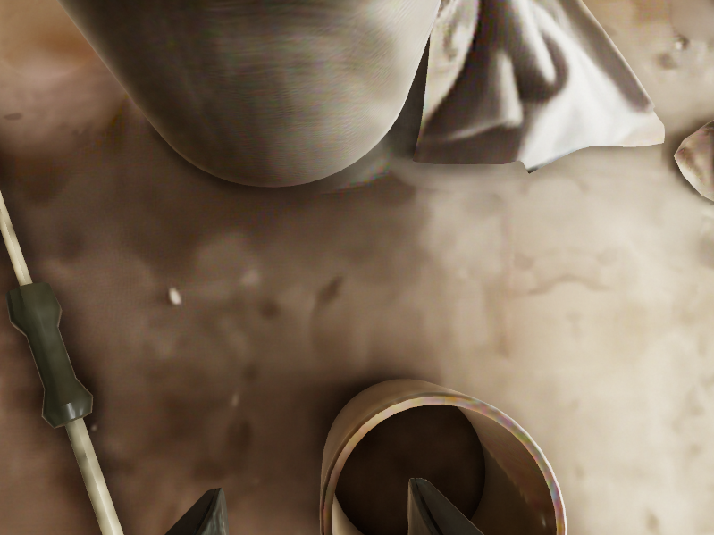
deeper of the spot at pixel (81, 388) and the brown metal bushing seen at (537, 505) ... the spot at pixel (81, 388)
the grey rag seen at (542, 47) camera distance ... 14.8 cm
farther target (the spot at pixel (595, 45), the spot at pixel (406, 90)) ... the spot at pixel (595, 45)
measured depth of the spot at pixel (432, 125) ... 15.6 cm
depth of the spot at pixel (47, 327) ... 13.4 cm
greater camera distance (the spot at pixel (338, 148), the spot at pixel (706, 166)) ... the spot at pixel (706, 166)
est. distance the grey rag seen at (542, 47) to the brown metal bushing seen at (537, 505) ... 14.2 cm
